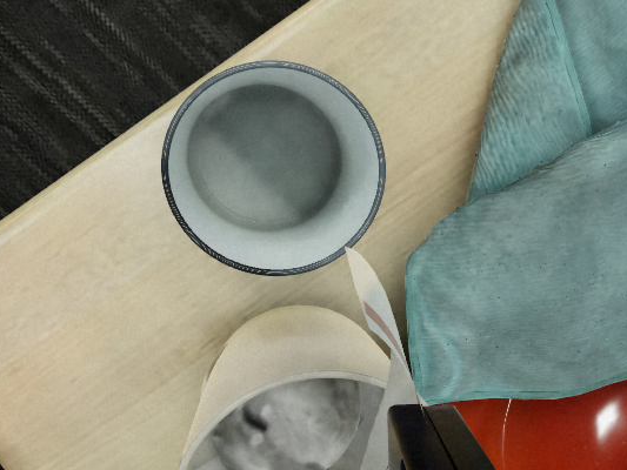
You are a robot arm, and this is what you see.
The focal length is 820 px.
direct distance the spot at pixel (253, 374)–the white mug at (287, 131) (meters): 0.125
dist the sachet at (362, 276) to the spot at pixel (544, 447) (meters): 0.239
the spot at pixel (224, 246) to the spot at pixel (198, 370) straight line (meters): 0.109
camera proximity the sachet at (362, 276) vs the spot at pixel (53, 123): sachet at (362, 276)
the white mug at (287, 131) range from camera (meters): 0.357
the spot at pixel (538, 397) camera depth (meters): 0.360
distance camera to the spot at pixel (253, 374) (meters): 0.273
far object the spot at pixel (544, 447) vs the spot at pixel (224, 246): spot at pixel (544, 447)
